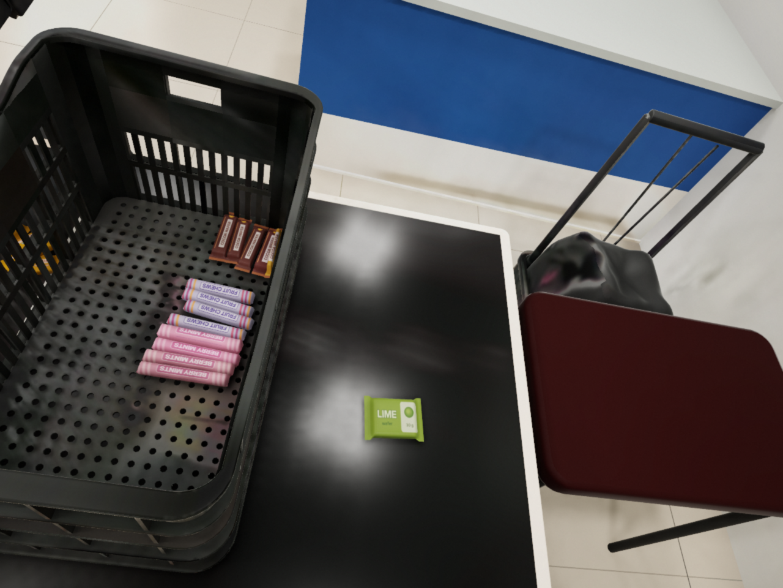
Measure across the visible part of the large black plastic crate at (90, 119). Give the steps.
True size ≈ 63.8 cm
Opposite edges: (90, 562), (168, 51)
Apparent size = √((168 − 90)² + (562 − 51)²) = 517 px
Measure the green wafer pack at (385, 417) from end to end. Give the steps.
True size ≈ 9.4 cm
Opposite edges: (364, 417), (421, 419)
Apparent size = √((421 − 364)² + (419 − 417)²) = 57 px
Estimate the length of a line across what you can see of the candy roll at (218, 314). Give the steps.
True size ≈ 11.0 cm
Opposite edges: (184, 304), (252, 325)
Apparent size = √((252 − 184)² + (325 − 304)²) = 71 px
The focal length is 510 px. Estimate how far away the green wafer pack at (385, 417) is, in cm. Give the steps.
Distance = focal length × true size / apparent size = 510 × 9.4 / 57 = 84.1 cm
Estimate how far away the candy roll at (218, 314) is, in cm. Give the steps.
Distance = focal length × true size / apparent size = 510 × 11.0 / 71 = 79.0 cm
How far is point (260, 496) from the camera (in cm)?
71.3
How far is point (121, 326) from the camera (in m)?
0.79
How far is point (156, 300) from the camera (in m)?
0.82
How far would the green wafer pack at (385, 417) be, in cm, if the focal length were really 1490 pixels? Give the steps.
Distance = focal length × true size / apparent size = 1490 × 9.4 / 57 = 245.7 cm
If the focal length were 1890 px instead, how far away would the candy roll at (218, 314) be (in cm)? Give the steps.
Distance = focal length × true size / apparent size = 1890 × 11.0 / 71 = 292.8 cm
